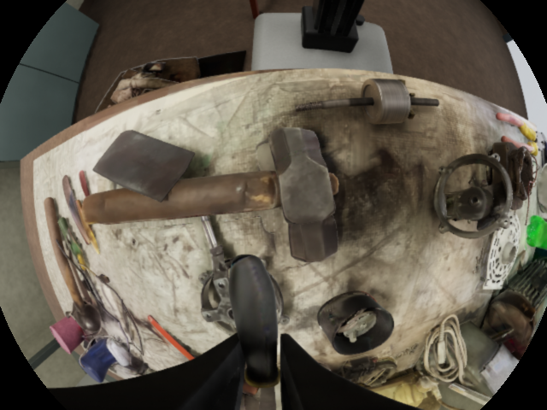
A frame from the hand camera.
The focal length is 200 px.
Distance from the fingertips to the dark round container seen at (335,308): 5 in.
Relative to the gripper, the hammer seen at (307,224) is on the right.
Getting the TCP in line with the dark grey sheet seen at (139,169) takes 5 in left and 4 in up.
For a straight-on approach to the silver motor rotor seen at (390,97), shift the end effector 4 in right and 6 in up.
The dark grey sheet seen at (139,169) lies ahead of the gripper tips, along the gripper axis, by 4 in.
Relative to the camera, the silver motor rotor seen at (390,97) sits at a depth of 5 in.
In the gripper's forward direction, the gap from the tips to the hammer seen at (307,224) measures 3 in.
